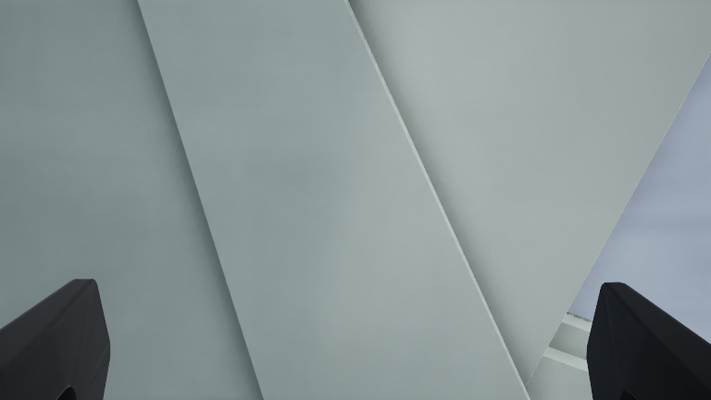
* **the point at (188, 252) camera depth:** 22.2 cm.
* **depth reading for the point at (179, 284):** 22.7 cm.
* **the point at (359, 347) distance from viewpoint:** 22.5 cm.
